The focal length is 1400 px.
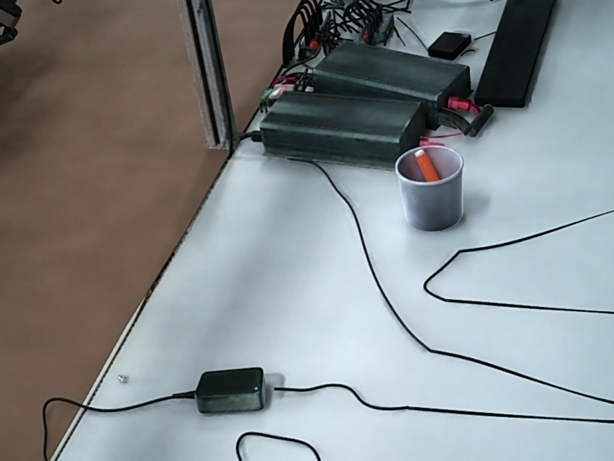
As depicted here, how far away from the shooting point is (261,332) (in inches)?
75.73

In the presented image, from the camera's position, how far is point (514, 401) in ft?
5.758

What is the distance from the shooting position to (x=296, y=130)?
222.8cm

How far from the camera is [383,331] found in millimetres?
1893

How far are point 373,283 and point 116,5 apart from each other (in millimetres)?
1064

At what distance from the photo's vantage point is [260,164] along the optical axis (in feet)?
7.414

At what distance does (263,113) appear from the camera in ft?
7.826

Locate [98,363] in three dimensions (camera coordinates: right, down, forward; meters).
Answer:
(-0.283, 0.181, 1.908)

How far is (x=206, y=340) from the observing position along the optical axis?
192.5 cm

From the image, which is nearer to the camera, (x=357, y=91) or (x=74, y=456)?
(x=74, y=456)

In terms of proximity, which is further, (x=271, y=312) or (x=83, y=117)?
(x=83, y=117)

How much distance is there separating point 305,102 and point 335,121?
8.1 centimetres

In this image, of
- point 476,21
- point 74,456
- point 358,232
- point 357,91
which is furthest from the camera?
point 476,21

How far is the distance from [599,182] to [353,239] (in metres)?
0.381

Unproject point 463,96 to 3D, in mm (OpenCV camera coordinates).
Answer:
(260, -221, 2329)

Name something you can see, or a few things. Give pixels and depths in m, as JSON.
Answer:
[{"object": "pen pot", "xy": [430, 204], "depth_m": 2.021}, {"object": "power brick", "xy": [245, 383], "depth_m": 1.797}, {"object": "orange marker", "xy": [420, 155], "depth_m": 2.060}, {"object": "small black box", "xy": [452, 42], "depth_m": 2.463}, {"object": "power supply", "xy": [308, 122], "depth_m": 2.235}]

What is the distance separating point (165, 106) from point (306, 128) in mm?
330

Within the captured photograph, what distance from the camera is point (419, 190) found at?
200.9cm
